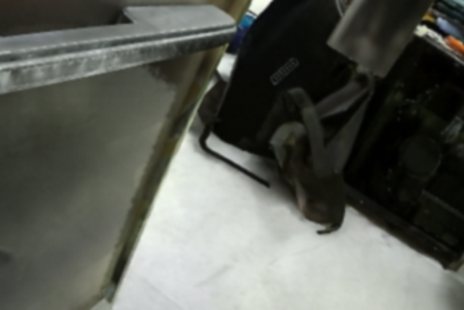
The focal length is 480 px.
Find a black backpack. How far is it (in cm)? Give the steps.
Pixel: (313, 138)
Edges: (300, 208), (335, 59)
Apparent size = sqrt((335 - 300)^2 + (208 - 59)^2) = 153 px
True size: about 32.6 cm
Distance from the camera = focal length * true size / apparent size = 480 * 32.6 / 153 = 102.3 cm
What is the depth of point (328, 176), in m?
1.035
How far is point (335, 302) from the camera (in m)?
0.820
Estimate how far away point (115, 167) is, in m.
0.382
